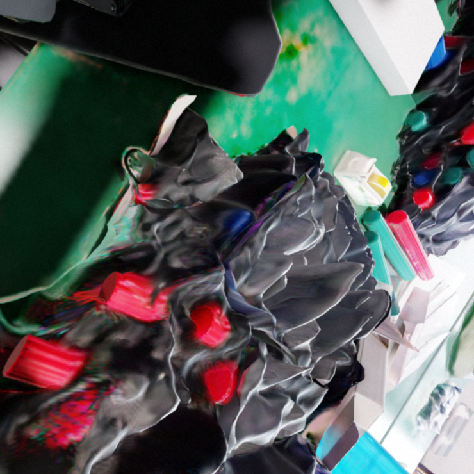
Lengthwise, the white tape dispenser at (355, 179) comes in at around 12 cm.
In the real scene, the bag at (291, 239) and the white tape dispenser at (355, 179) are separated by 28 cm, point to point.
Ranking the white tape dispenser at (355, 179) and the bag at (291, 239) by depth, the farther comes out as the white tape dispenser.
